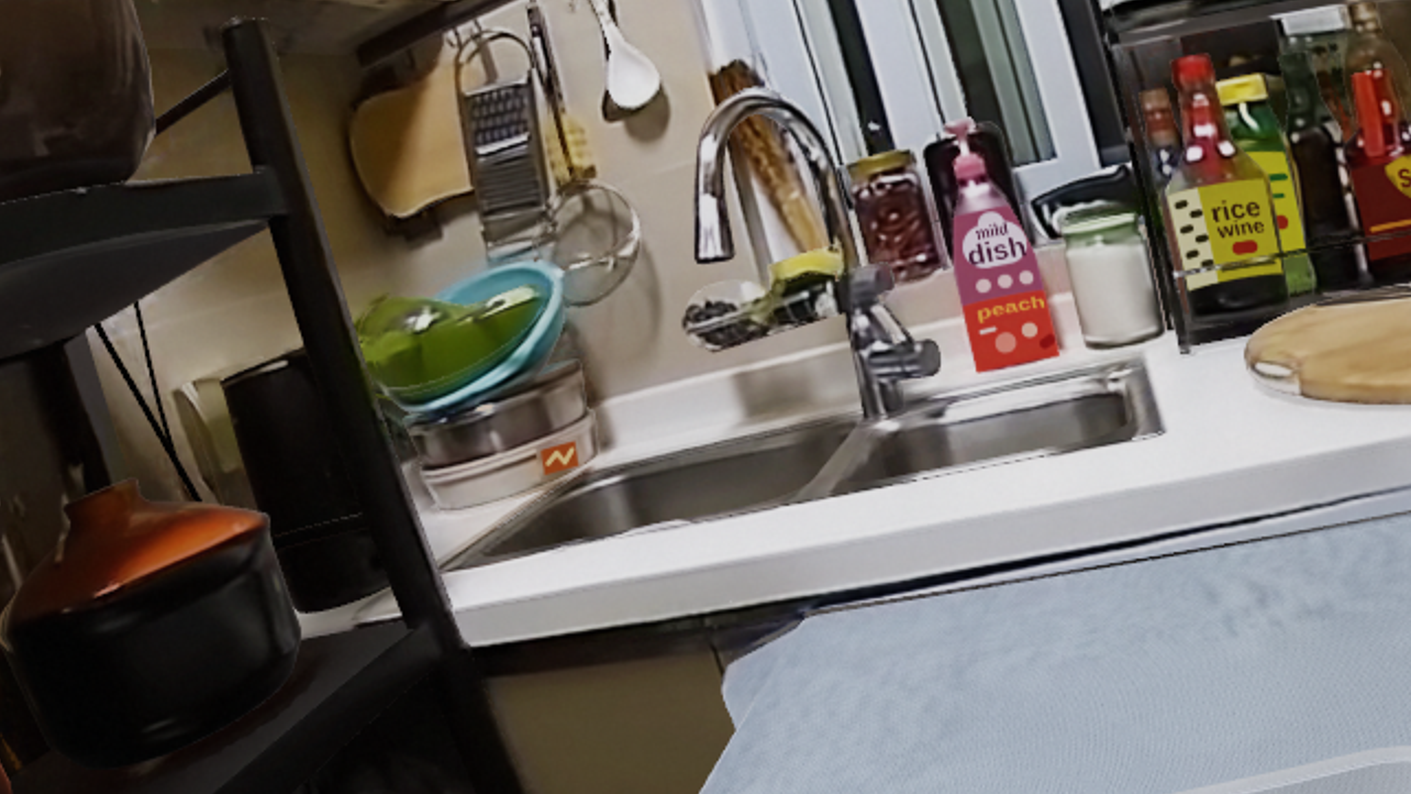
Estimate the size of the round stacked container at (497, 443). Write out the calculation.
True size ~ 23.4 cm
Edge pixels: (420, 470), (592, 409)
Apparent size = sqrt((592 - 420)**2 + (470 - 409)**2) = 182 px
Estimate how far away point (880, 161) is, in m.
1.24
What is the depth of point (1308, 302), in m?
1.04
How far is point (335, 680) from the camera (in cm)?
75.1
